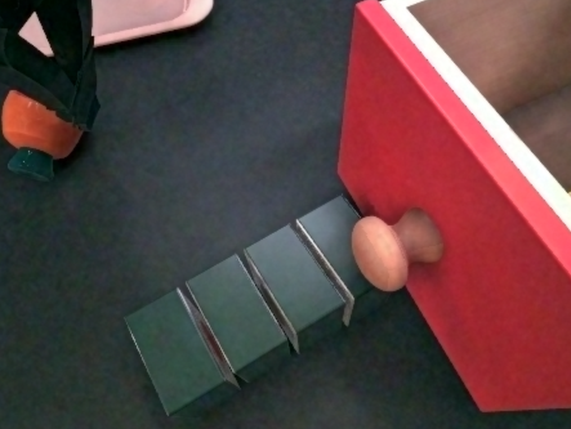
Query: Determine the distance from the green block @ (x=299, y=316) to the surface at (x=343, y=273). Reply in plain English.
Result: Straight line: 2.1 centimetres.
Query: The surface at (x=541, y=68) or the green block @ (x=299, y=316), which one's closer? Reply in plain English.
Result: That's the green block @ (x=299, y=316).
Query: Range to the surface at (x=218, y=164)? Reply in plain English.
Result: Estimated at 22.1 centimetres.
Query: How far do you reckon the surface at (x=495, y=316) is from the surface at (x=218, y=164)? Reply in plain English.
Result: My estimate is 14.8 centimetres.
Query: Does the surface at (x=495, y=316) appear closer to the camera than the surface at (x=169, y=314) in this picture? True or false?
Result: true
